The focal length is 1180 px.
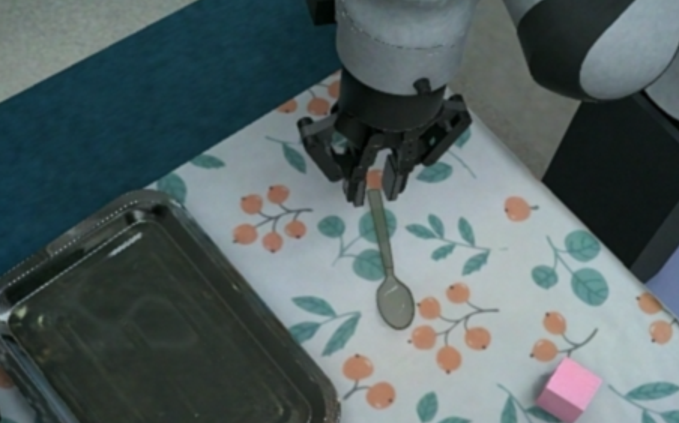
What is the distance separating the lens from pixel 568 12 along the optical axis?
0.658 metres

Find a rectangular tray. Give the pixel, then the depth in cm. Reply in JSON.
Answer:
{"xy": [137, 354], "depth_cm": 92.4}

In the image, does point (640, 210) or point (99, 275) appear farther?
point (640, 210)

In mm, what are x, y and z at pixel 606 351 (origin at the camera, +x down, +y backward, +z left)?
(117, -973, -222)

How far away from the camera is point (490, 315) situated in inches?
38.48

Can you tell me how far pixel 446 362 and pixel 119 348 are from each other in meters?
0.260

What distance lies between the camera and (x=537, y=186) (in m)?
1.047

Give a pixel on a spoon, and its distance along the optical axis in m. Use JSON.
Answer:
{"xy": [394, 297], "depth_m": 0.975}

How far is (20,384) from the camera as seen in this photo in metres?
0.886

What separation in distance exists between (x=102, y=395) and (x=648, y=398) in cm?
43.6

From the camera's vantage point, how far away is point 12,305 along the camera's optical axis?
3.054 feet

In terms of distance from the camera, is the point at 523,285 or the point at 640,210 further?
the point at 640,210

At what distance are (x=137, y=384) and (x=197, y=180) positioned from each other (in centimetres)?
19.0

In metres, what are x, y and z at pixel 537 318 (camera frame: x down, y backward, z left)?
(0.090, -0.981, -0.165)

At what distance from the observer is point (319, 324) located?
0.955 m

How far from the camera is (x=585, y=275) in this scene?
39.66 inches

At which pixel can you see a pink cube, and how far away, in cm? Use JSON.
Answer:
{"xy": [561, 390], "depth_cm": 91.1}

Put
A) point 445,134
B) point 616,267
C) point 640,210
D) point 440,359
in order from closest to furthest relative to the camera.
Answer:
point 445,134 → point 440,359 → point 616,267 → point 640,210

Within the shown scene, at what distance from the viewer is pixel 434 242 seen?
1.006 meters

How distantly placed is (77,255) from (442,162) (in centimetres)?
32.5
